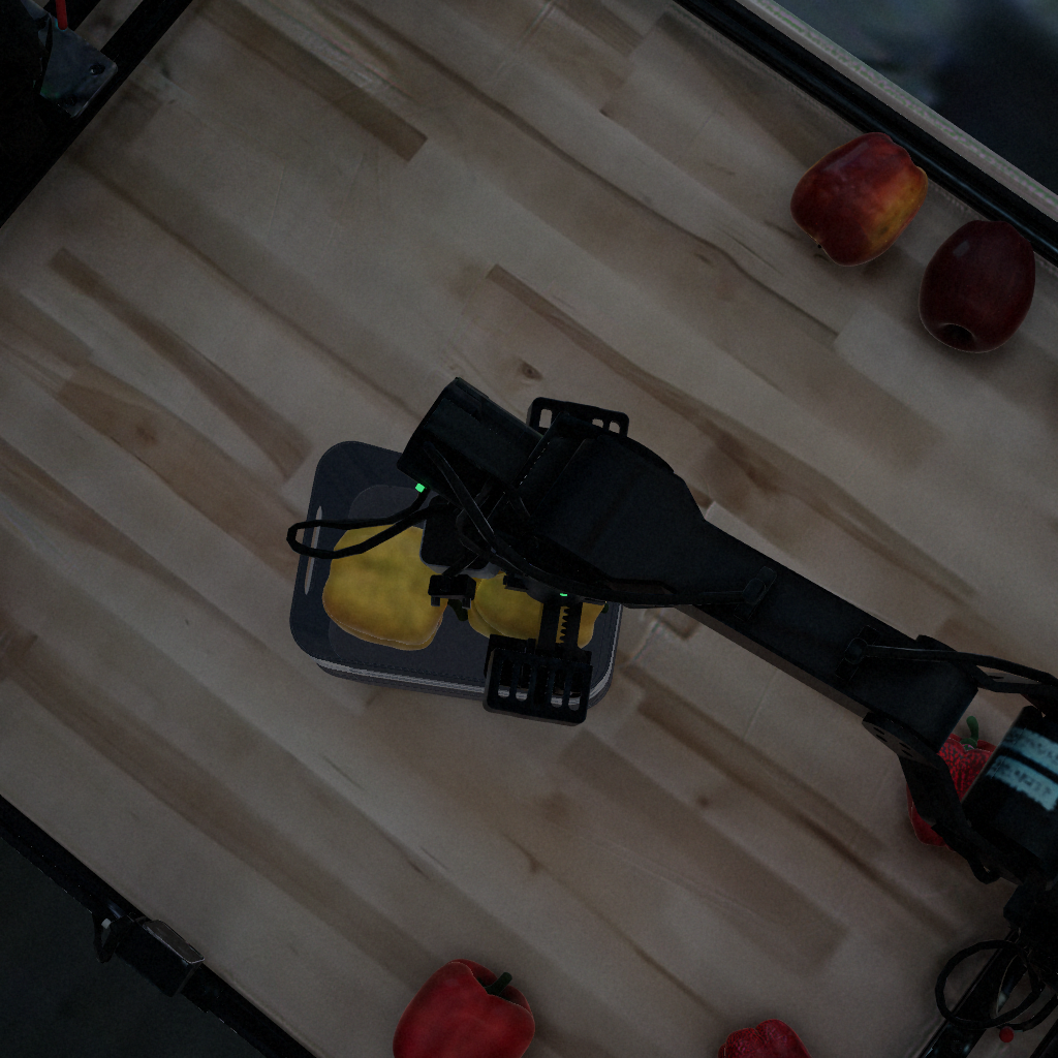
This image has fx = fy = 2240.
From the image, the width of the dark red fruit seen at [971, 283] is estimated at 0.07 m.
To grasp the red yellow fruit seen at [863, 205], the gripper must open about 0.08 m.
